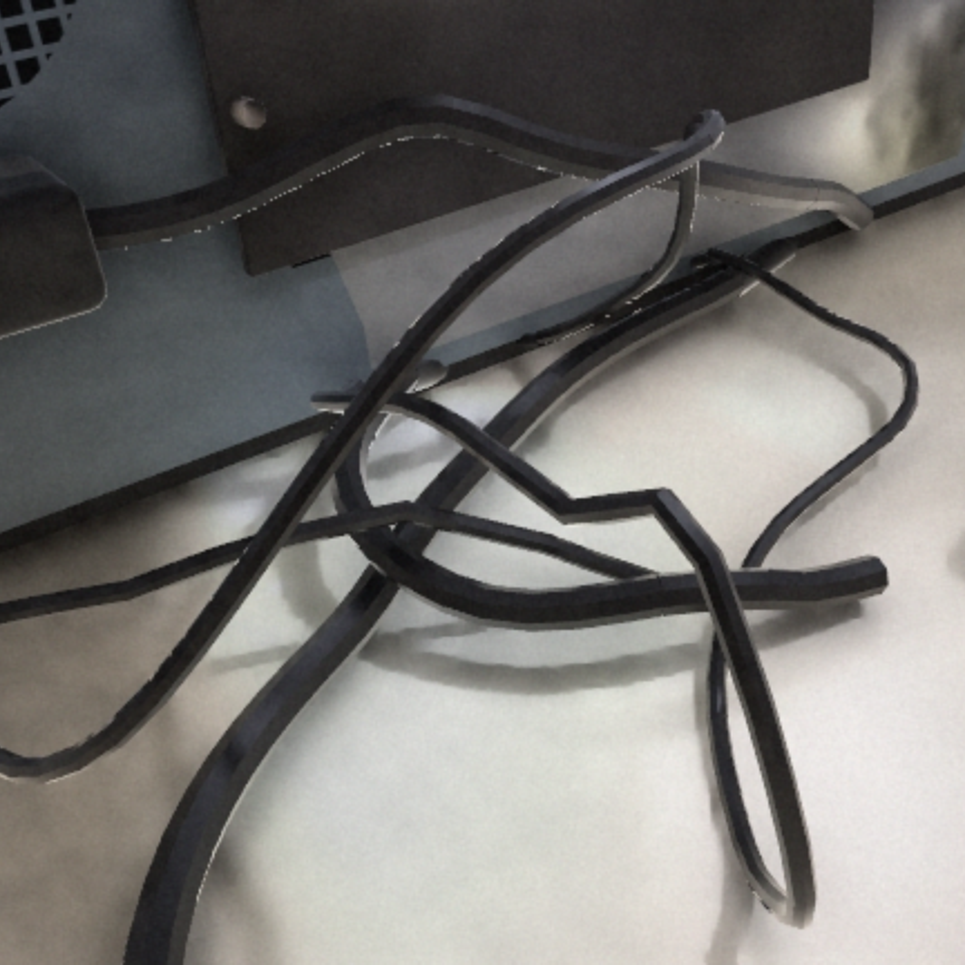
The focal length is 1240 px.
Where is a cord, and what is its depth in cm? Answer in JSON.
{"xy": [543, 615], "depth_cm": 19.3}
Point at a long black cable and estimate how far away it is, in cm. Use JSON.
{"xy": [345, 635], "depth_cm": 20.5}
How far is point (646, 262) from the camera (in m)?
0.303
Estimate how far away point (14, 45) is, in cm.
21.1
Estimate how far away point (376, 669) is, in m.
0.208
